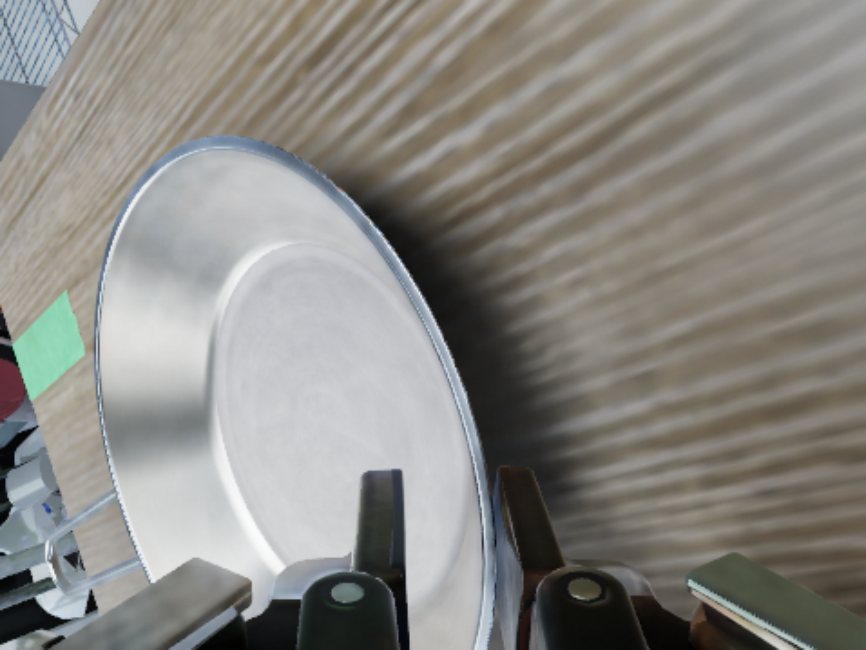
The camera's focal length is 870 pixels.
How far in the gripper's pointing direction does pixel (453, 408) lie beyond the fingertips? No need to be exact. Around 2 cm
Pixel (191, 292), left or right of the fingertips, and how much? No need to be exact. 6 cm to the left
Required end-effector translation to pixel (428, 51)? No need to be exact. 0 cm to the left, then 8 cm up, then 3 cm forward
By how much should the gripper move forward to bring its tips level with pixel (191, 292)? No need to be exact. Around 7 cm
